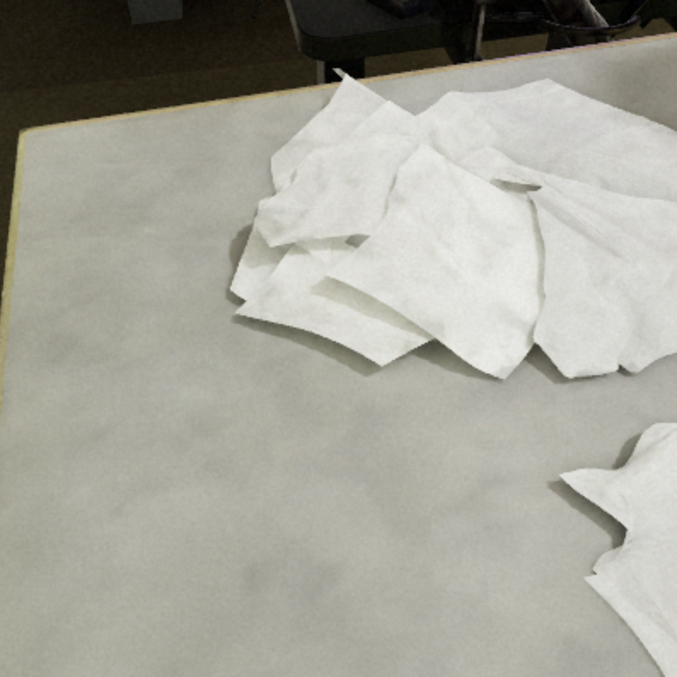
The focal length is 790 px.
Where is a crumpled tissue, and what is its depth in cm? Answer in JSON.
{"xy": [628, 319], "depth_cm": 46.1}
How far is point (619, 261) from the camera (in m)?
0.481
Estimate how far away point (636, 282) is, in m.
0.473
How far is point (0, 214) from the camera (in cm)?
186.8
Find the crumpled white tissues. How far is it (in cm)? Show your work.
Location: (444, 248)
Edge pixels: (387, 213), (542, 309)
Apparent span = √((542 - 387)² + (309 - 213)²) = 182 px
Real span ≈ 11.2 cm
Depth = focal length · real span / apparent span = 790 · 11.2 / 182 = 48.6 cm
